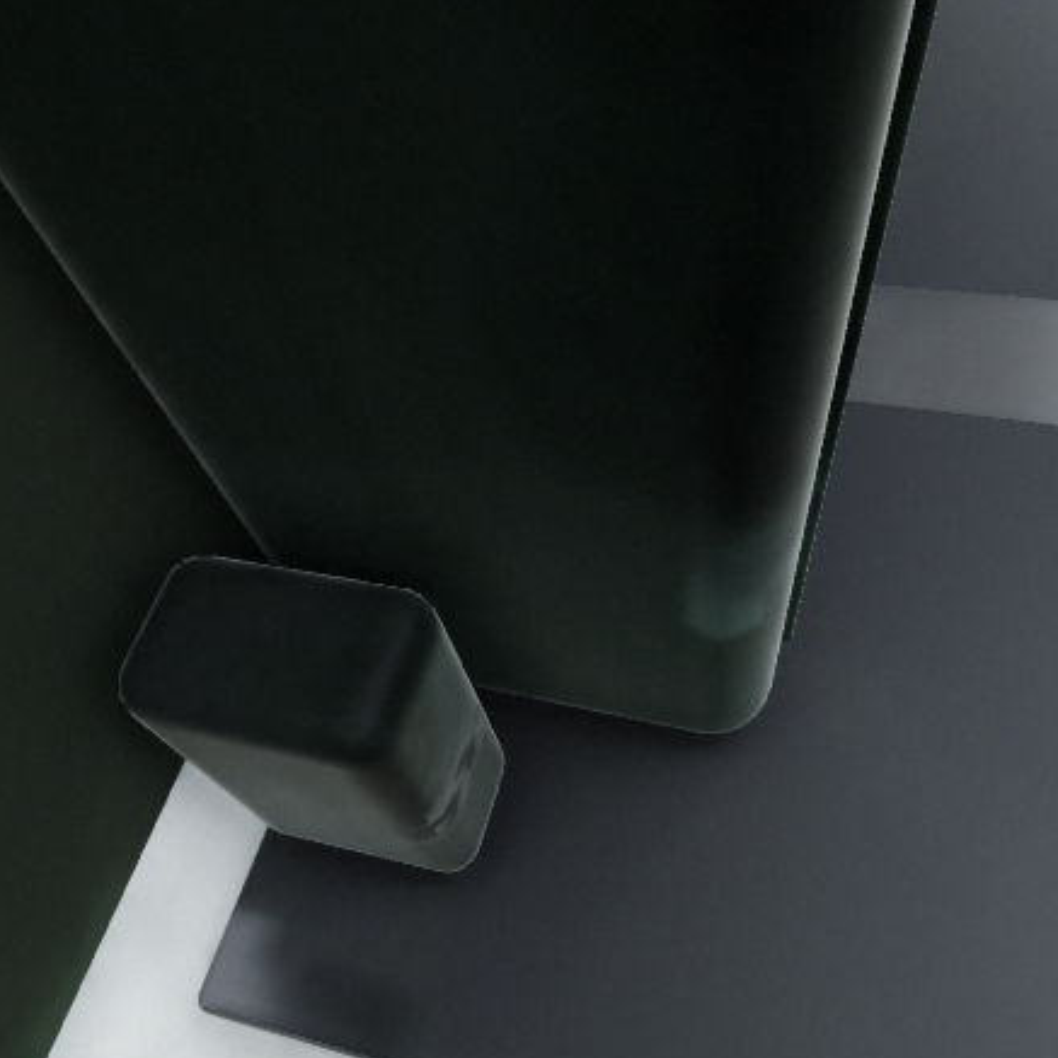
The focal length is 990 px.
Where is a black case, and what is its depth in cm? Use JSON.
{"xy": [311, 739], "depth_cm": 17.1}
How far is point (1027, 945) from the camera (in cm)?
21.5
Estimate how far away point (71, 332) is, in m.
0.164
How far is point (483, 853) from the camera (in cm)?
24.1
